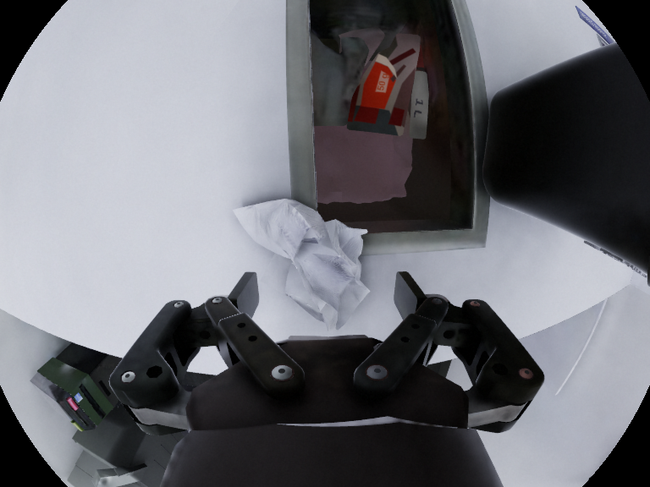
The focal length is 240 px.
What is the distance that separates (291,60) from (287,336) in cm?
22.6

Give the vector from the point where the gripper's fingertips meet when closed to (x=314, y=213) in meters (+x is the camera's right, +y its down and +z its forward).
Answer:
(-0.009, -0.045, 0.011)

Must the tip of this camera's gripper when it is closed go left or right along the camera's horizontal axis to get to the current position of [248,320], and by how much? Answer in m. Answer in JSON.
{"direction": "left", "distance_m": 0.029}

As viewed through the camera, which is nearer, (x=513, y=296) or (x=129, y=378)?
(x=129, y=378)

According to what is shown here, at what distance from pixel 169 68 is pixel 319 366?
23.2cm

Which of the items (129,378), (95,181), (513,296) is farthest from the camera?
(513,296)

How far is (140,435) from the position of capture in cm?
88.1

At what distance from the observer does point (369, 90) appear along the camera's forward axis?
33.0 cm

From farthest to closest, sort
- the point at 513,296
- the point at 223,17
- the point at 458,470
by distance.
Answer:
1. the point at 513,296
2. the point at 223,17
3. the point at 458,470

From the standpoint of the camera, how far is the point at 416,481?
1.7cm

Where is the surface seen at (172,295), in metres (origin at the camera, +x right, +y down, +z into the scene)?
(-0.143, 0.049, 0.194)

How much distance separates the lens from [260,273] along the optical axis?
18.9 centimetres

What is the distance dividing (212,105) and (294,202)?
0.100 m

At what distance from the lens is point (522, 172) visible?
0.362 ft

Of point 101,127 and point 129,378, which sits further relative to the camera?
point 101,127

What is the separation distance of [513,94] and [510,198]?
0.075 metres

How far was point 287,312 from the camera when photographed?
0.200m

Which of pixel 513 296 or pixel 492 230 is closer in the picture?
pixel 492 230

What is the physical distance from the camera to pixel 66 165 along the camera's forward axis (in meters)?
0.150

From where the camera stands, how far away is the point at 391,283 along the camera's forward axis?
19.4cm

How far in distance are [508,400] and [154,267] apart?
0.255 m

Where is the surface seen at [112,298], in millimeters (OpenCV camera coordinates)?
(-239, 62, 196)

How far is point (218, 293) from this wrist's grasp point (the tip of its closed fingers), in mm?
100

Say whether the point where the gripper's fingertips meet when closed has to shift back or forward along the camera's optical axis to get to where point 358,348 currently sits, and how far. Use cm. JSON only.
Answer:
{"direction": "back", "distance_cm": 8.2}

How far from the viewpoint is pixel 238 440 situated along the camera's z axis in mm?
24

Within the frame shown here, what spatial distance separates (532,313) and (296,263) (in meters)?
0.291

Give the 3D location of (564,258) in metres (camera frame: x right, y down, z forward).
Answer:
(0.292, 0.018, 0.196)
